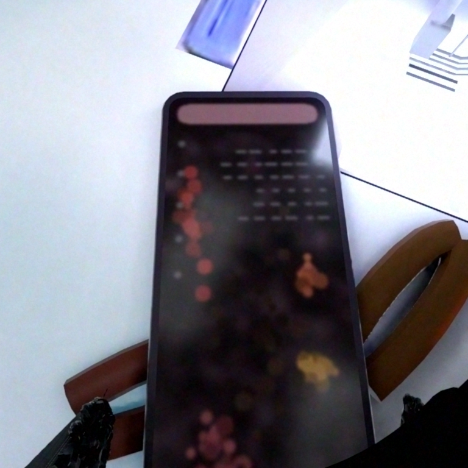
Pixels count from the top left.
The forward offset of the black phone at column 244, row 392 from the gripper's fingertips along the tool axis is 6 mm.
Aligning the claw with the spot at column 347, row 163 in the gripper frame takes 45 mm right and 57 mm up.
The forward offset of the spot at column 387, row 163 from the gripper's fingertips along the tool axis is 83 mm.
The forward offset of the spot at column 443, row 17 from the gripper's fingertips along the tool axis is 91 mm.
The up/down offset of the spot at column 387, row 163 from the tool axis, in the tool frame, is 57 mm up.
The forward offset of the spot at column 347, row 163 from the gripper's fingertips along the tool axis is 82 mm.
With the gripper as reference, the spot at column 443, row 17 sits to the right.
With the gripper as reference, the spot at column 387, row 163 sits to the right.
